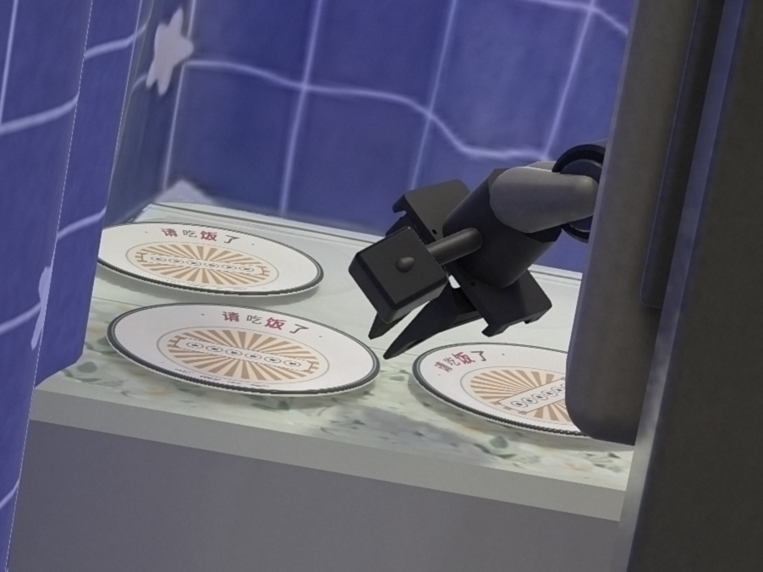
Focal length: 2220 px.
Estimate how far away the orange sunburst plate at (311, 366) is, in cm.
144.8
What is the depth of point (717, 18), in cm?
98.6
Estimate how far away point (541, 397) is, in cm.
147.8
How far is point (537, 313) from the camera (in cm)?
135.6
